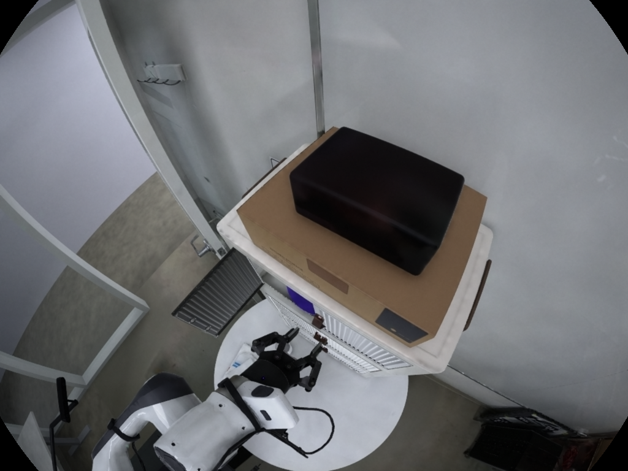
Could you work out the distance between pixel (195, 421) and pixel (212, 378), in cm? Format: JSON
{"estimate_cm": 177.3}
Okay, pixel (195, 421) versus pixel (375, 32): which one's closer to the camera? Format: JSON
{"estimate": "pixel (195, 421)"}
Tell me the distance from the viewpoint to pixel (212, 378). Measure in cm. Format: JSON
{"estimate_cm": 162.0}
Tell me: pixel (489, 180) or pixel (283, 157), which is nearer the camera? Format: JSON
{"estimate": "pixel (489, 180)"}
